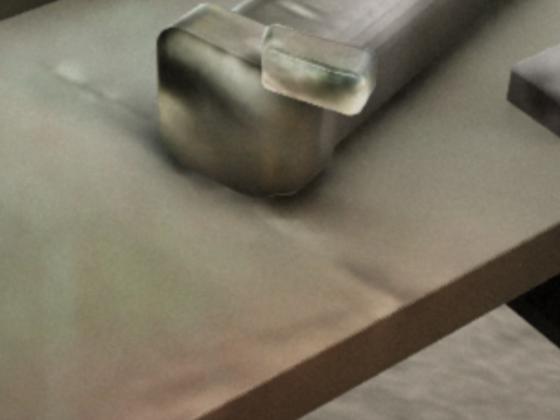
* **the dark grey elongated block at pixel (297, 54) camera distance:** 37.1 centimetres
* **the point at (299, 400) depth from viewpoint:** 36.9 centimetres
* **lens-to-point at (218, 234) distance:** 39.4 centimetres
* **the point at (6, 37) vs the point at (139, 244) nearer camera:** The point at (139, 244)
